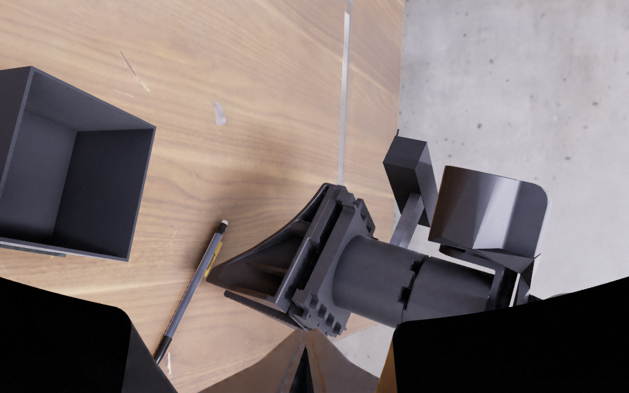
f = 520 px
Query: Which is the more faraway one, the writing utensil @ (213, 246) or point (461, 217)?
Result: The writing utensil @ (213, 246)
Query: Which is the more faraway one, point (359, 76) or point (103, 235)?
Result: Point (359, 76)
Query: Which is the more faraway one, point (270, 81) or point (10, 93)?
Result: Point (270, 81)
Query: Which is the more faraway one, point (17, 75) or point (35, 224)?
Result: Point (35, 224)
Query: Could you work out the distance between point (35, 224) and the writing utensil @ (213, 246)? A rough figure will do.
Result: 0.17 m
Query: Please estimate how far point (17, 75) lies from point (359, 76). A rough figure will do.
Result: 0.58 m
